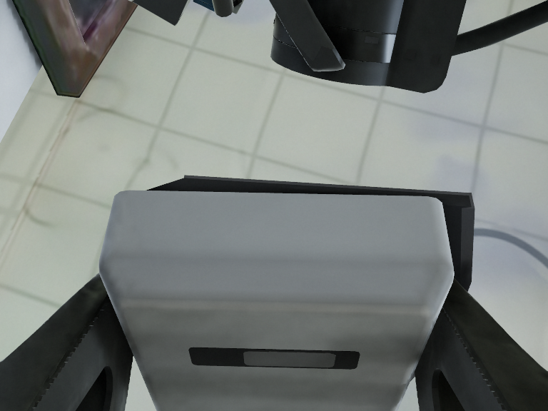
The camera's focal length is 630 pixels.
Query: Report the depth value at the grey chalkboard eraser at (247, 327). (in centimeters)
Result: 9 centimeters
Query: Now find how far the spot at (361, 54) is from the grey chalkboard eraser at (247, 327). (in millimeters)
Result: 160 millimeters
